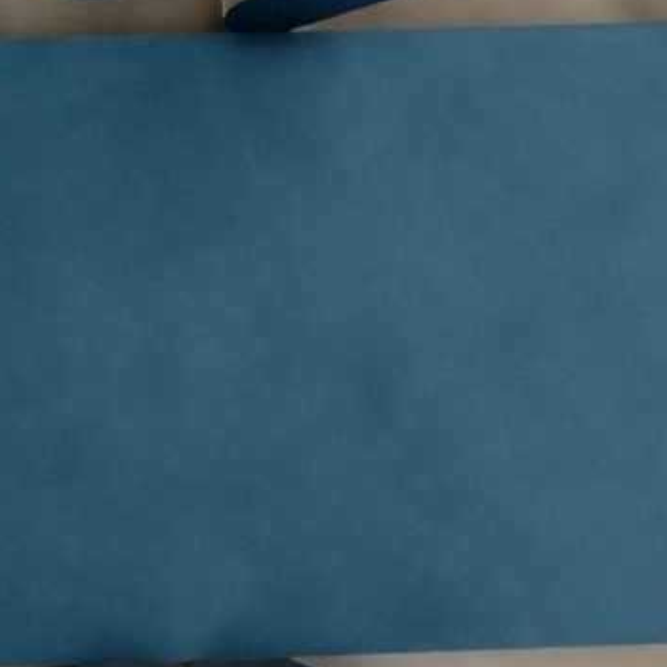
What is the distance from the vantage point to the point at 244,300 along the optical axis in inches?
5.85

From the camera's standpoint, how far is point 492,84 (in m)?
0.17

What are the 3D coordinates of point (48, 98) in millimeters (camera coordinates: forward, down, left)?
(140, -59, 71)

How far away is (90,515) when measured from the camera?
0.14 metres

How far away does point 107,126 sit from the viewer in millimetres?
143

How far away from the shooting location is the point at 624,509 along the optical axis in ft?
0.55

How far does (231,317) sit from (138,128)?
5.2 cm

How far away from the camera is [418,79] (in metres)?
0.16

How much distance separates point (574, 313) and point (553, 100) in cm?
5.4

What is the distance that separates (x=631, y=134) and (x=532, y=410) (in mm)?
74

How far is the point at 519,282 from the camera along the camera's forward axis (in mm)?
165

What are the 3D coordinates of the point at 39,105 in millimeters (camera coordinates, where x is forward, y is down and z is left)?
(139, -57, 73)

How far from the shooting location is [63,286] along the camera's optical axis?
0.14 m
